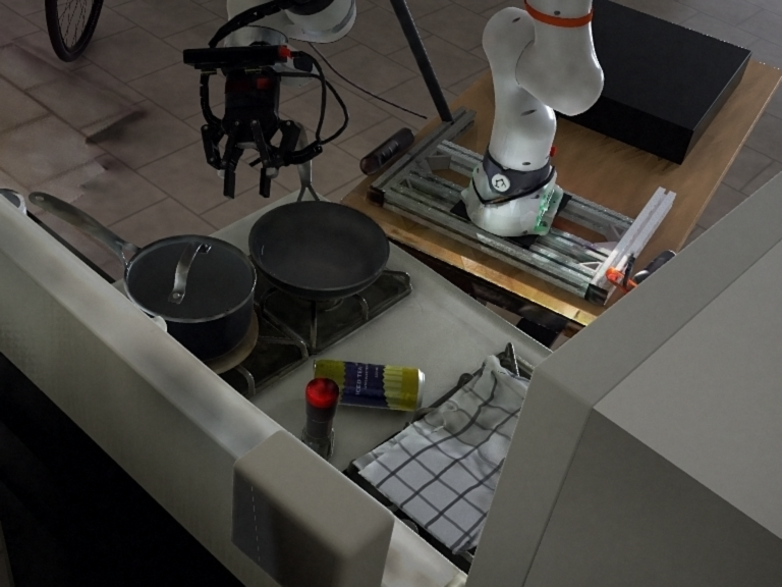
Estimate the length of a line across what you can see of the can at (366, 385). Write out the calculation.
Real size ≈ 5.6 cm
Endpoints: (365, 406), (369, 363)
Size in the image = √((369 − 365)² + (406 − 363)²) = 43 px
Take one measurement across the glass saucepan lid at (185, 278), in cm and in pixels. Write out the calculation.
Real size ≈ 16.8 cm
Endpoints: (123, 278), (256, 278)
Size in the image = 256 − 123 = 133 px
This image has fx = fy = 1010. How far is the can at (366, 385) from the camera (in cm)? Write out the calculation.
Distance = focal length × real size ÷ size in the image = 1010 × 5.6 ÷ 43 = 131.5 cm
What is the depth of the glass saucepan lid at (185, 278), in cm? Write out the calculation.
Distance = focal length × real size ÷ size in the image = 1010 × 16.8 ÷ 133 = 127.6 cm
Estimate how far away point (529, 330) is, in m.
2.680
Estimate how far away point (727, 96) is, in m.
2.429
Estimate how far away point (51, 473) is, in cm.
124.4
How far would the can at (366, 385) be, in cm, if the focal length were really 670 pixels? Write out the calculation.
Distance = focal length × real size ÷ size in the image = 670 × 5.6 ÷ 43 = 87.3 cm
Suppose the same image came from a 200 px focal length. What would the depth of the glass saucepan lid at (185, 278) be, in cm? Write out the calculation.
Distance = focal length × real size ÷ size in the image = 200 × 16.8 ÷ 133 = 25.3 cm
